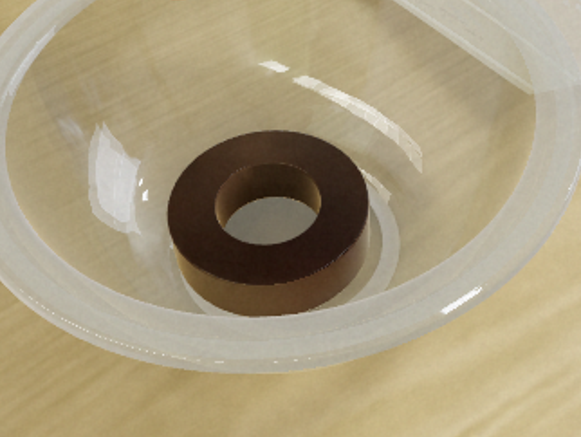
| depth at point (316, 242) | 29 cm. |
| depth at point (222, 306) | 30 cm. |
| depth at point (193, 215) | 30 cm. |
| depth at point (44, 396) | 29 cm. |
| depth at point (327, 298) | 30 cm. |
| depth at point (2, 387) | 30 cm. |
